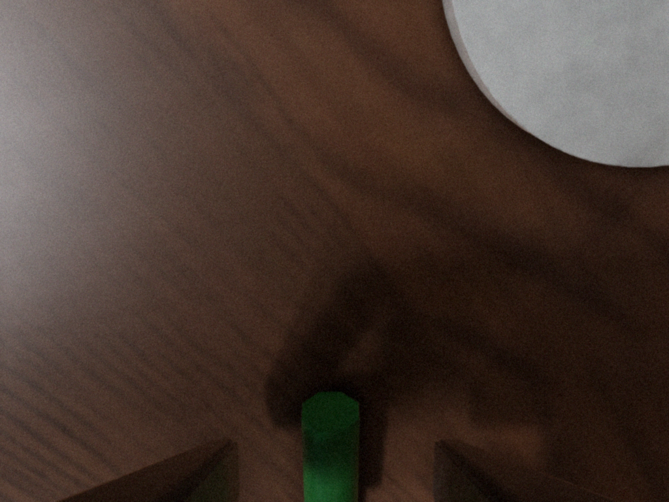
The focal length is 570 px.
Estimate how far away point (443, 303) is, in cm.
13.8
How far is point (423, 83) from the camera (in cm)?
11.8
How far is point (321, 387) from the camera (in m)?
0.15
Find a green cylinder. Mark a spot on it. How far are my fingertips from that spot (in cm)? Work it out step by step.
Where the fingertips would meet: pixel (336, 466), depth ≈ 13.7 cm
Green cylinder: pixel (324, 447), depth ≈ 13.4 cm
Forward = object depth - fingertip depth = 13.4 - 13.7 = -0.3 cm
Right of the fingertips ≈ -0.3 cm
Down from the fingertips ≈ -0.6 cm
Straight-line distance = √(forward² + right² + down²) = √((-0.3)² + (-0.3)² + (-0.6)²) = 0.7 cm
